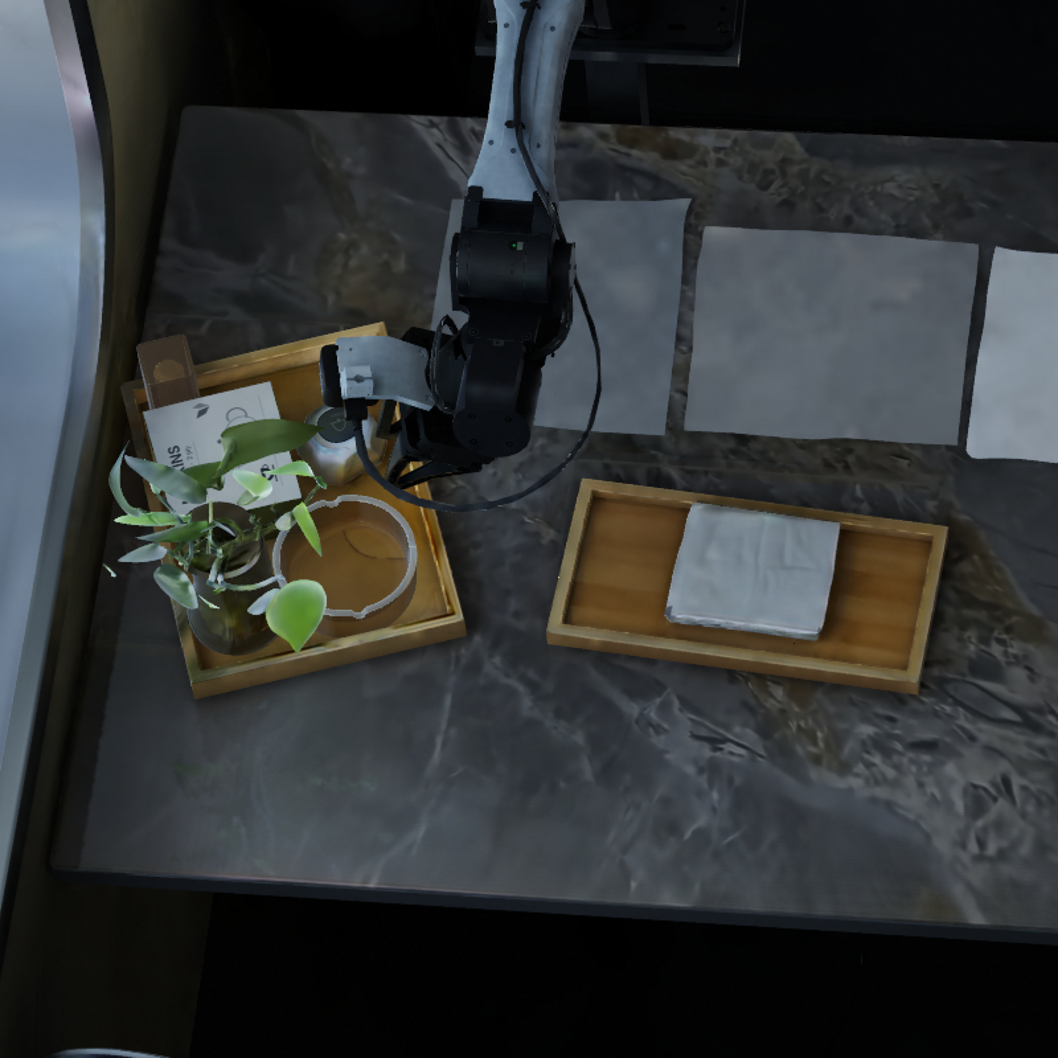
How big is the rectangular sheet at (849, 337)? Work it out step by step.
Actual size ≈ 21.0 cm
Opposite edges: (693, 326), (966, 346)
Size in the image = √((966 - 693)² + (346 - 326)²) = 274 px
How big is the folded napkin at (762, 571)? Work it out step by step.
Actual size ≈ 11.8 cm
Opposite edges: (676, 559), (831, 581)
Size in the image = √((831 - 676)² + (581 - 559)²) = 157 px
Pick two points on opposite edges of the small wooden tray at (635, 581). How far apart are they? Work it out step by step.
Actual size ≈ 28.1 cm
Opposite edges: (562, 559), (934, 610)
Size in the image = √((934 - 562)² + (610 - 559)²) = 375 px
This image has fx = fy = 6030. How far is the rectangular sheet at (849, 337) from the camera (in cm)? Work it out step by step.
Distance = focal length · actual size / size in the image = 6030 · 21.0 / 274 = 462.2 cm
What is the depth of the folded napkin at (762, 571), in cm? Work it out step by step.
Distance = focal length · actual size / size in the image = 6030 · 11.8 / 157 = 453.2 cm
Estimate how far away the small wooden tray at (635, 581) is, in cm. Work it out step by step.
Distance = focal length · actual size / size in the image = 6030 · 28.1 / 375 = 451.8 cm
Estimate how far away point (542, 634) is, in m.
4.525
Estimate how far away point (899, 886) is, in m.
4.377
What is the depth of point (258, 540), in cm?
444.8
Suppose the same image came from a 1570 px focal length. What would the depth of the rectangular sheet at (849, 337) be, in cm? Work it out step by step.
Distance = focal length · actual size / size in the image = 1570 · 21.0 / 274 = 120.3 cm
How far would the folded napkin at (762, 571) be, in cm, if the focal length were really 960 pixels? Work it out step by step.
Distance = focal length · actual size / size in the image = 960 · 11.8 / 157 = 72.2 cm
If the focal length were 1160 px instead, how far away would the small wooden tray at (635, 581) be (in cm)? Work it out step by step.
Distance = focal length · actual size / size in the image = 1160 · 28.1 / 375 = 86.9 cm
